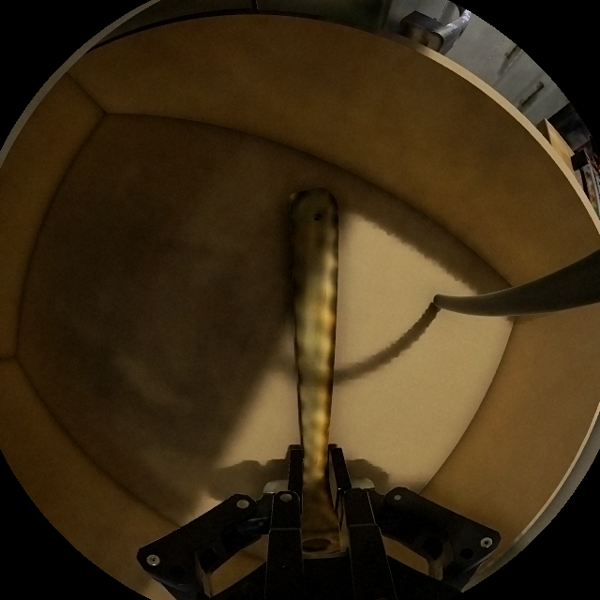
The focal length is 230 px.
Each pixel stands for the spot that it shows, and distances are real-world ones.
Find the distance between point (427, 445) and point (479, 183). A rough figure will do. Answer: ~0.17 m
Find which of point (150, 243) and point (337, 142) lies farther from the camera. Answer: Point (150, 243)
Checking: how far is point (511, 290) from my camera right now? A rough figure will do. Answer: ~0.05 m
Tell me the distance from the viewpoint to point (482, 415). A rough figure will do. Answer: ~0.12 m
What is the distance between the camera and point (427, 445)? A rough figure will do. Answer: ~0.13 m
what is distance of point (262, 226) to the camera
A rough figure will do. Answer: ~0.13 m
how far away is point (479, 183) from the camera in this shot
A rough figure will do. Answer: ~0.08 m
